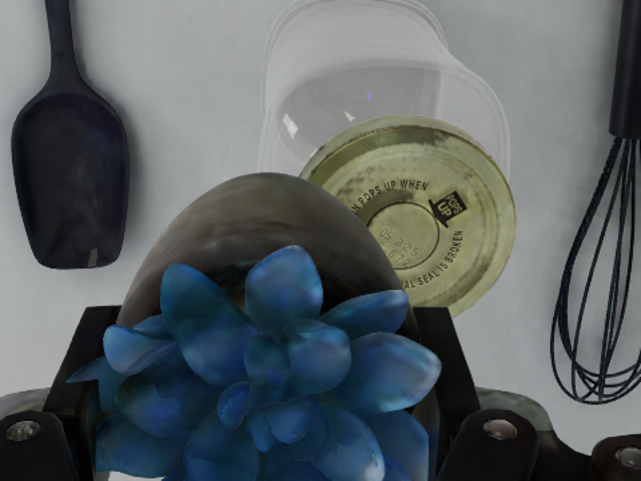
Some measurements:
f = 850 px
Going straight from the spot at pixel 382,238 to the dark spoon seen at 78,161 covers 0.21 m.
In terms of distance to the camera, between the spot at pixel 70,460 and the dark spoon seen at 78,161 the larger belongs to the dark spoon seen at 78,161.
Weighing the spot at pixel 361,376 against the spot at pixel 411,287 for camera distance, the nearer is the spot at pixel 361,376.
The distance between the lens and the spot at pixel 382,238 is 0.24 m.
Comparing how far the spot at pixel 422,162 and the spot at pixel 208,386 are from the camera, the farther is the spot at pixel 422,162.
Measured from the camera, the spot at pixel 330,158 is 0.23 m away.
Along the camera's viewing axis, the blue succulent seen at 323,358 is 0.14 m out.
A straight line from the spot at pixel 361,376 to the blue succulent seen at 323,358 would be 0.01 m long.
